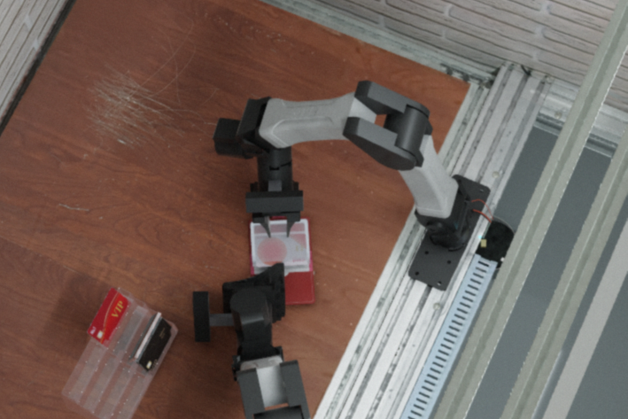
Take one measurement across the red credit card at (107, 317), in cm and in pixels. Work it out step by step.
True size ≈ 8.5 cm
Edges: (95, 339), (120, 294)
Apparent size = √((120 - 95)² + (339 - 294)²) = 51 px
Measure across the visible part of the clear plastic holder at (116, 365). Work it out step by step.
True size ≈ 20.4 cm
Edges: (89, 418), (148, 307)
Apparent size = √((148 - 89)² + (418 - 307)²) = 126 px
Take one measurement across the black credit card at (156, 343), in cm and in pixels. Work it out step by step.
True size ≈ 8.5 cm
Edges: (143, 368), (168, 323)
Apparent size = √((168 - 143)² + (368 - 323)²) = 51 px
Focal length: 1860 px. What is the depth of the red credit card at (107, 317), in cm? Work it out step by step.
Distance = focal length · true size / apparent size = 1860 · 8.5 / 51 = 310.0 cm
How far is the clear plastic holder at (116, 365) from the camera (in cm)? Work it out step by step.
Distance = focal length · true size / apparent size = 1860 · 20.4 / 126 = 301.1 cm
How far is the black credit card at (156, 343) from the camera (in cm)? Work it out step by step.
Distance = focal length · true size / apparent size = 1860 · 8.5 / 51 = 310.0 cm
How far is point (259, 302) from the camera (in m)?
2.886
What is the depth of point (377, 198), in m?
3.128
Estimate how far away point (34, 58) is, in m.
3.276
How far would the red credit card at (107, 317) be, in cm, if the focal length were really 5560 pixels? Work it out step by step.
Distance = focal length · true size / apparent size = 5560 · 8.5 / 51 = 926.7 cm
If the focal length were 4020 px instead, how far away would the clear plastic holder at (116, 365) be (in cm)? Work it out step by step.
Distance = focal length · true size / apparent size = 4020 · 20.4 / 126 = 650.9 cm
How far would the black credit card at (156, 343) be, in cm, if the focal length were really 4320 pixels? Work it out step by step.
Distance = focal length · true size / apparent size = 4320 · 8.5 / 51 = 720.0 cm
